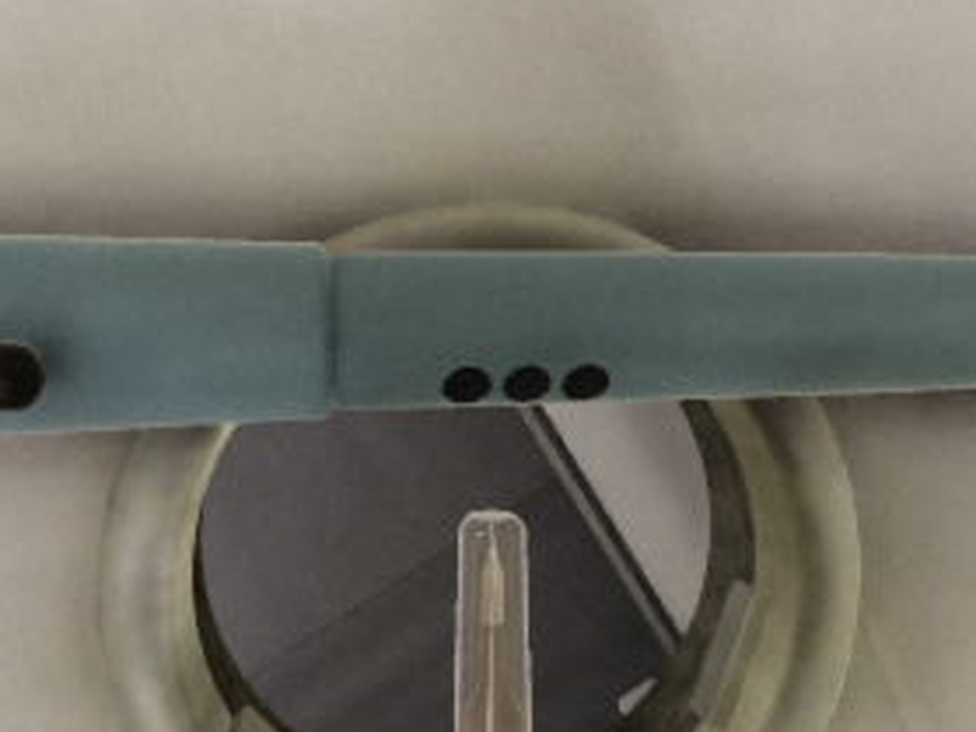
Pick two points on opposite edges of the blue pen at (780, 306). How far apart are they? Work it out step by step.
Real size: about 1.1 cm
Edge pixels: (780, 253), (780, 394)
Size in pixels = 394 - 253 = 141 px
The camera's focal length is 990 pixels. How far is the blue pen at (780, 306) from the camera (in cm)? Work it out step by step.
Depth = focal length * real size / size in pixels = 990 * 1.1 / 141 = 7.7 cm
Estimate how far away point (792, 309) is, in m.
0.077
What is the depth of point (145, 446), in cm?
8.3
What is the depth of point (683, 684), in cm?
11.4
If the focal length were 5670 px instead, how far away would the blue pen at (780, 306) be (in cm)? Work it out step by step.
Depth = focal length * real size / size in pixels = 5670 * 1.1 / 141 = 44.2 cm
